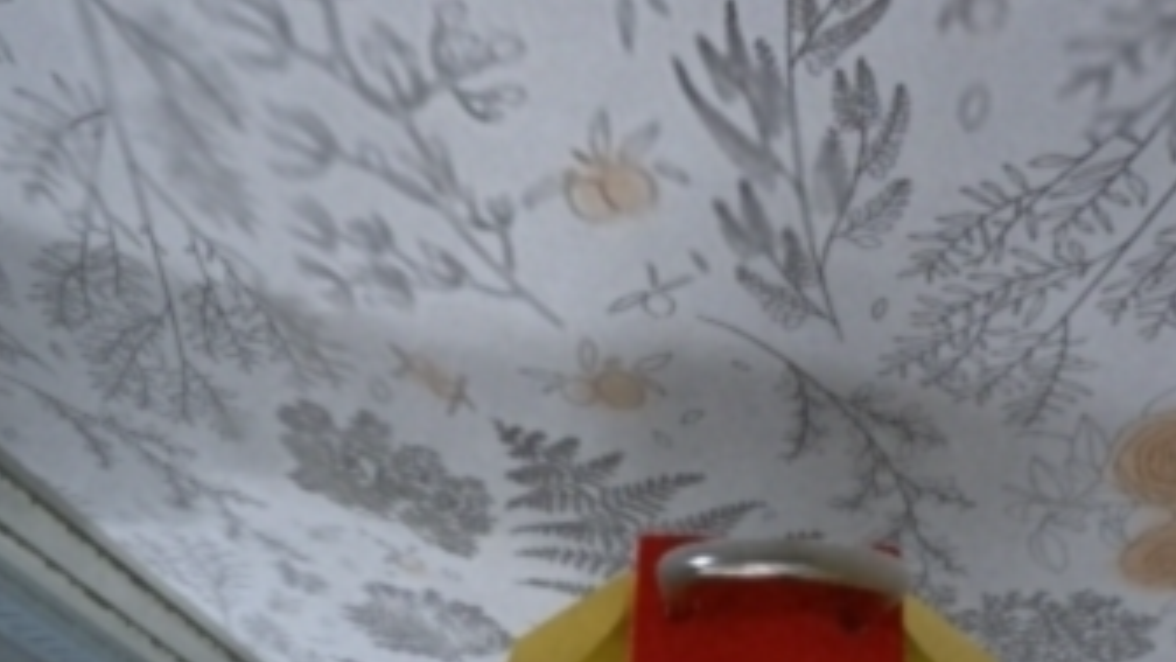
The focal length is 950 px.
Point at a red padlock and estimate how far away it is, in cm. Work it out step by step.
Location: (708, 646)
Endpoints: (633, 610), (902, 627)
Size in the image = √((902 - 633)² + (627 - 610)²) = 270 px
Actual size ≈ 3.8 cm
Distance = focal length × actual size / size in the image = 950 × 3.8 / 270 = 13.4 cm
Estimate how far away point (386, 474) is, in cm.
26.2
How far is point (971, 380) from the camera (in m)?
0.199
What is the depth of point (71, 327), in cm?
23.2
